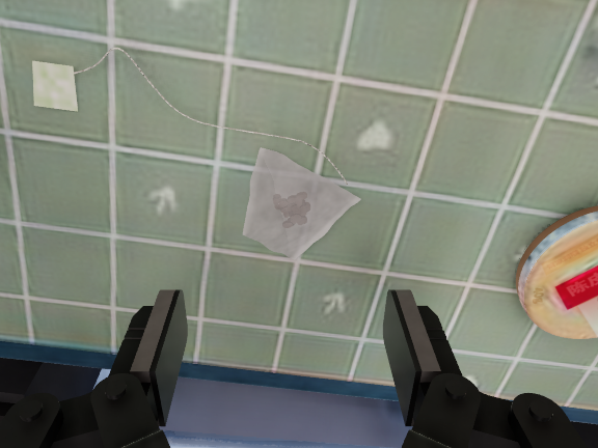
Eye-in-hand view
From the camera's viewpoint, is the tea bag tag at (52, 84) closer in than the round tin at (593, 256)? Answer yes or no.
Answer:
yes
What distance separates the point at (538, 397) from the camera?
Answer:
121mm
how far away is the point at (535, 386) from the camera in this shot
Answer:
320mm
the camera and the point at (110, 219) more than 300mm apart? Answer yes or no.
Answer:
no
depth of the point at (173, 430)
Answer:
427mm
Next: the point at (127, 104) or the point at (378, 256), which is closer to the camera?
Answer:
the point at (127, 104)
